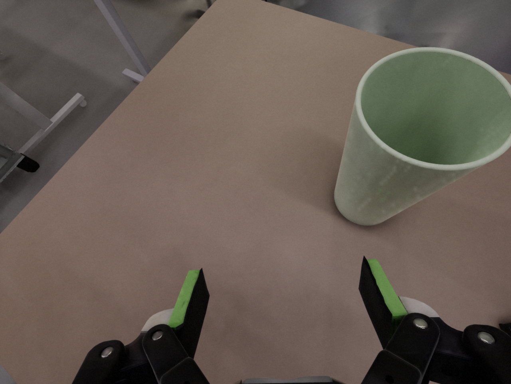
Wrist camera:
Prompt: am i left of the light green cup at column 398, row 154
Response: Yes.

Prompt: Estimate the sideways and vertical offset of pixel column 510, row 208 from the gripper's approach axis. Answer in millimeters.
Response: 247 millimeters to the right, then 20 millimeters down.

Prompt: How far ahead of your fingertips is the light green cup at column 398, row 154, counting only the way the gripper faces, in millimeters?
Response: 11 millimeters.

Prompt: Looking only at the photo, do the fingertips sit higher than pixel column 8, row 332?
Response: Yes.

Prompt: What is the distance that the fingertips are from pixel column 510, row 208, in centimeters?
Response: 28 centimeters.

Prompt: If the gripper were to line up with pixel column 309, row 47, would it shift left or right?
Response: Right.

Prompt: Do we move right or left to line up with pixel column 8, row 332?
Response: Left.

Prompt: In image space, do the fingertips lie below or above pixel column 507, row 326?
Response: Above.

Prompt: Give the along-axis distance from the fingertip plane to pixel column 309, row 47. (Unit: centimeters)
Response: 32 centimeters.

